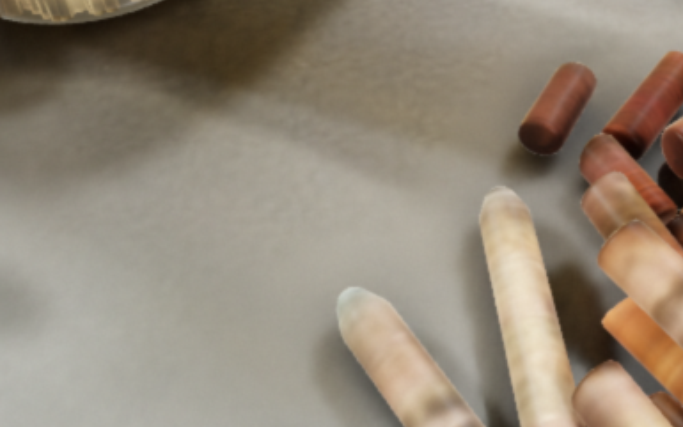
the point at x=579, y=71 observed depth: 147 millimetres.
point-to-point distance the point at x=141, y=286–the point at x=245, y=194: 22 millimetres.
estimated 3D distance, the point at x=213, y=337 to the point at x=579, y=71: 76 millimetres.
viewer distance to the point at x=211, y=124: 156 millimetres.
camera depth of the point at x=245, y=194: 145 millimetres.
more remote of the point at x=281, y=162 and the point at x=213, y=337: The point at x=281, y=162.
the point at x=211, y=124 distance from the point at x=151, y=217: 22 millimetres.
